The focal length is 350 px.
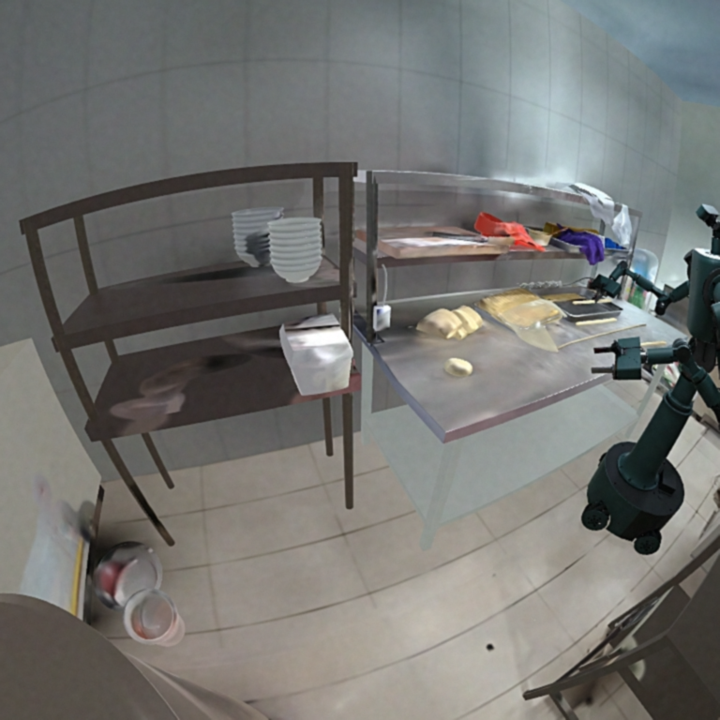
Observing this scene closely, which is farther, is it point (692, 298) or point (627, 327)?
point (627, 327)

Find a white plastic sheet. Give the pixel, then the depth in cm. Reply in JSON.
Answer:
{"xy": [602, 208], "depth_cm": 129.8}

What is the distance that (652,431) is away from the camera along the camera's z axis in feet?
3.60

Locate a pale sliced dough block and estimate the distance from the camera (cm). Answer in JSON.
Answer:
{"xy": [517, 310], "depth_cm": 132.6}

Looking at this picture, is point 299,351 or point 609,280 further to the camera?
point 609,280

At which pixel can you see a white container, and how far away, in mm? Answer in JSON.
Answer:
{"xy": [331, 356], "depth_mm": 949}

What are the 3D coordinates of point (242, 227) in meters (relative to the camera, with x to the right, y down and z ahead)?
(-0.372, -0.419, 1.015)

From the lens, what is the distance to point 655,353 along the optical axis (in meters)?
0.73

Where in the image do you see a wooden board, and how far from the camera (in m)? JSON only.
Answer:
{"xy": [401, 238], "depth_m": 1.171}

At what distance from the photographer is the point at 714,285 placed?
0.67m

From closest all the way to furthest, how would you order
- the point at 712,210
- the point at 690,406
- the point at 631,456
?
the point at 712,210 → the point at 690,406 → the point at 631,456

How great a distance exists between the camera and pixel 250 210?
112.7 centimetres

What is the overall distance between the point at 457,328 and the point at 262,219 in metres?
0.77

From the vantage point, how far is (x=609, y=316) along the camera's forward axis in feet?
4.90

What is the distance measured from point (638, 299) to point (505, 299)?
1.61m

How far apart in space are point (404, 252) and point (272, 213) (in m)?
0.44

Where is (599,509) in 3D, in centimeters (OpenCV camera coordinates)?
(107.9, 67.4, 122.6)

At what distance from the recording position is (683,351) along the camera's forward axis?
26.56 inches

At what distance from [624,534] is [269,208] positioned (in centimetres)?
202.3

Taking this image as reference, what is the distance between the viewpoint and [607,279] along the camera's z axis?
145.0cm

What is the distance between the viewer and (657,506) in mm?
1049
